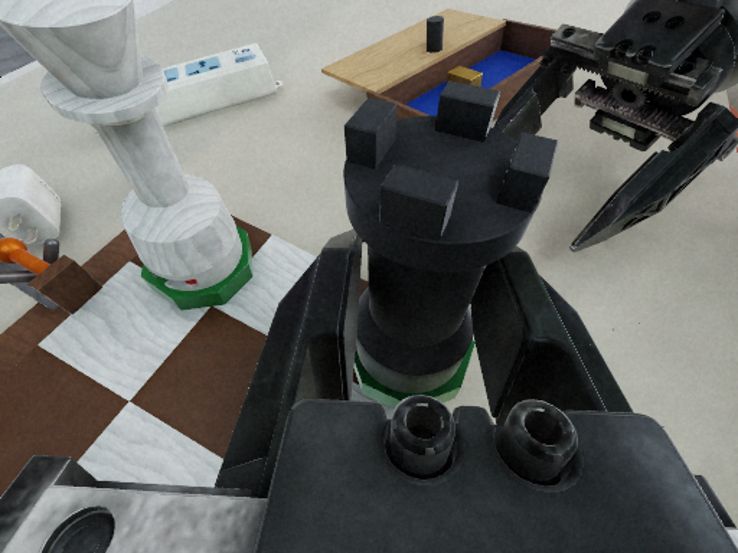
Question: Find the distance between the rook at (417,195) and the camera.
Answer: Somewhere near 5.5 cm.

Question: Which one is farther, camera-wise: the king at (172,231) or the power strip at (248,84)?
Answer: The power strip, I'd say.

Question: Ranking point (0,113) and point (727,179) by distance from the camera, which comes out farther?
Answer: It's point (0,113).

